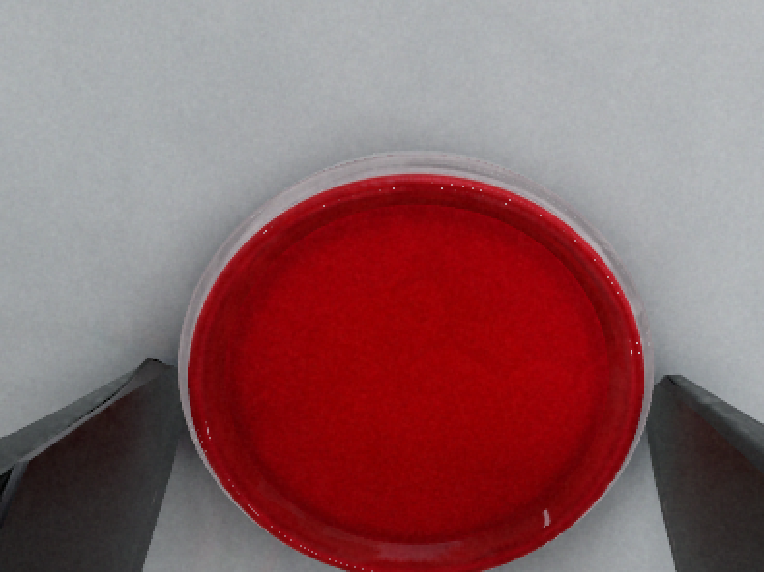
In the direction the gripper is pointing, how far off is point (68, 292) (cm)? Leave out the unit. 1.0
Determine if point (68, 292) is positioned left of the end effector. yes
